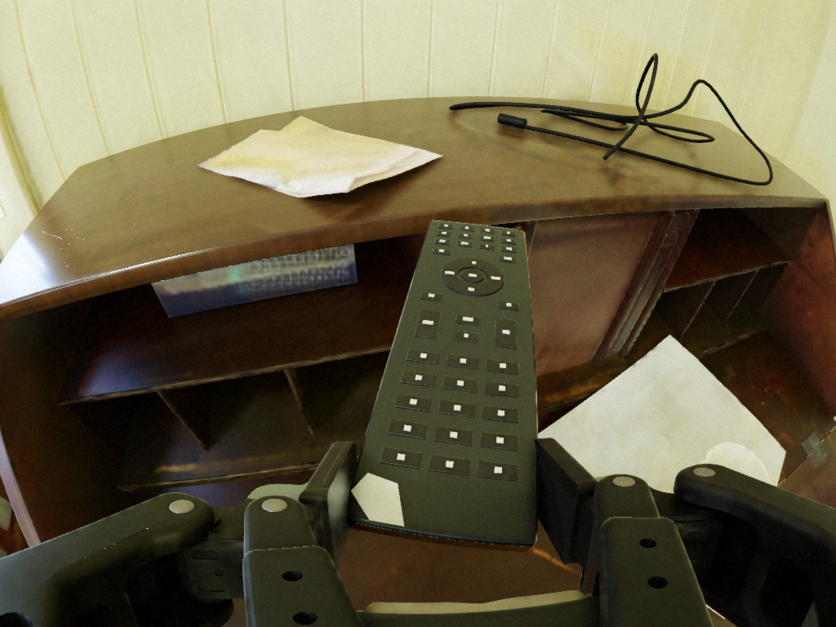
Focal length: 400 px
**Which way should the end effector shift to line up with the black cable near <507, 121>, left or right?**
right

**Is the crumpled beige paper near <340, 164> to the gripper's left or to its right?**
left

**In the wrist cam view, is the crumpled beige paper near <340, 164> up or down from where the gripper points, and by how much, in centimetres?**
15.5 centimetres up

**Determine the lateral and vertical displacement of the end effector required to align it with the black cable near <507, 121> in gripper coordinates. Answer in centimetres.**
7.8 centimetres right, then 23.2 centimetres up

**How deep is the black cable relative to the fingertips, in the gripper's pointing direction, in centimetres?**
about 23.0 centimetres

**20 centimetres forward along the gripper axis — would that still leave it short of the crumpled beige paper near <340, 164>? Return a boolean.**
false

